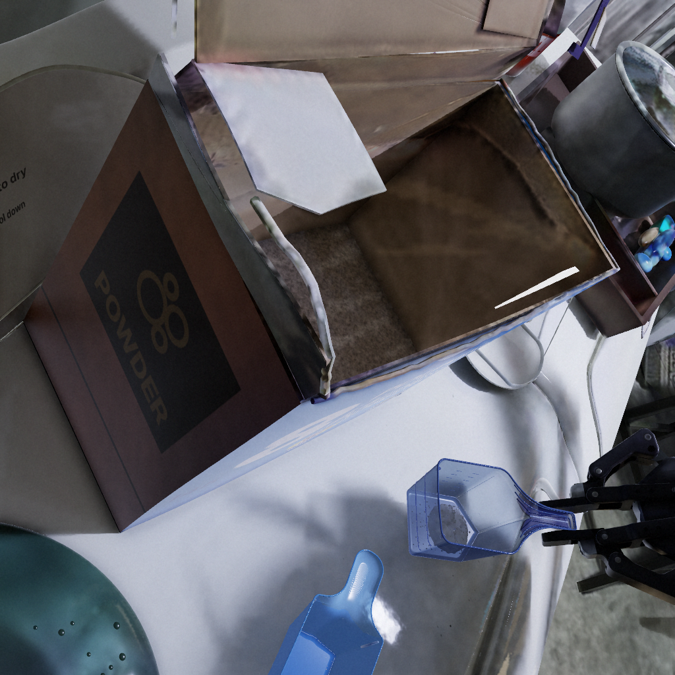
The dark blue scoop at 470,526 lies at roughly 61.2 centimetres from the camera.
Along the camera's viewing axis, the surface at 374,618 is 55.8 centimetres out.
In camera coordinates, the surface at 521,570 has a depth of 67.3 centimetres.
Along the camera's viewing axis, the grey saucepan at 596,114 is 86.8 centimetres out.
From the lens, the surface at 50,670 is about 41.7 centimetres away.
